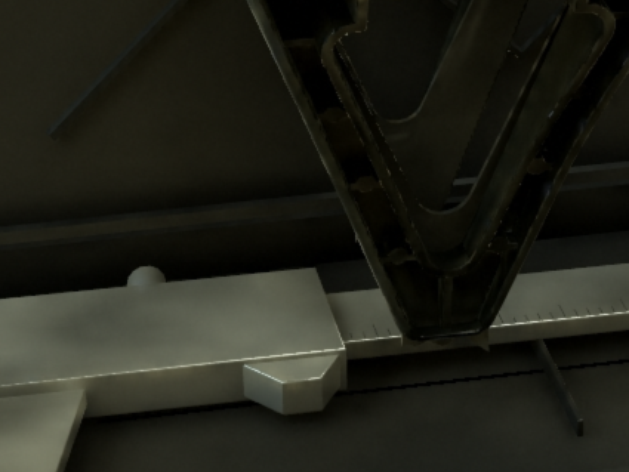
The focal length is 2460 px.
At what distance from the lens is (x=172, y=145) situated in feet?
1.377

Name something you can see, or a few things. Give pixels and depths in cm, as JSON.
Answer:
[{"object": "silver vernier caliper", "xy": [187, 341], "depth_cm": 37.9}]

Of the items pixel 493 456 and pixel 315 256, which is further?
pixel 315 256

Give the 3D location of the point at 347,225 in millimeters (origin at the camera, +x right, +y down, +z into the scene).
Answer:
(5, -2, 415)

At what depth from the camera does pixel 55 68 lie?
16.35 inches

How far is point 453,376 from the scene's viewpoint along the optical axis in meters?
0.384

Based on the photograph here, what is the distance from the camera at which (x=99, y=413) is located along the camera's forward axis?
14.70 inches

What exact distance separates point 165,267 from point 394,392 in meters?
0.053

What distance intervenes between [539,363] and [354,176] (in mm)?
51

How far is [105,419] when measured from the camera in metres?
0.376

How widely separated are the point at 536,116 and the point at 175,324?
0.225 feet

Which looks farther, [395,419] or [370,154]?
[395,419]

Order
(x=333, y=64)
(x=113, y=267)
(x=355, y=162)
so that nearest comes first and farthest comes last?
(x=333, y=64)
(x=355, y=162)
(x=113, y=267)

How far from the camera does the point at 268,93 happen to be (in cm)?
42.1

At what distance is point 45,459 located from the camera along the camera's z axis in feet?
1.160

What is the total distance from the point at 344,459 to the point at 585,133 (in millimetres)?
60

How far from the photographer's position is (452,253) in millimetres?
369

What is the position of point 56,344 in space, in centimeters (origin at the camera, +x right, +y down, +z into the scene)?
(-4.0, 1.7, 37.9)
